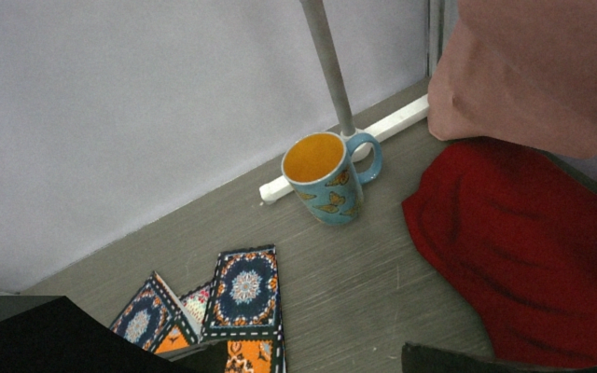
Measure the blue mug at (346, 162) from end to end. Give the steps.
Real size ≈ 12.2 cm
Endpoints: (300, 198), (376, 139)
Size in the image = √((376 - 300)² + (198 - 139)²) = 96 px
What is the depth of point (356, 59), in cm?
44.0
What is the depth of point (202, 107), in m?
0.43
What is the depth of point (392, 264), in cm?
29.1
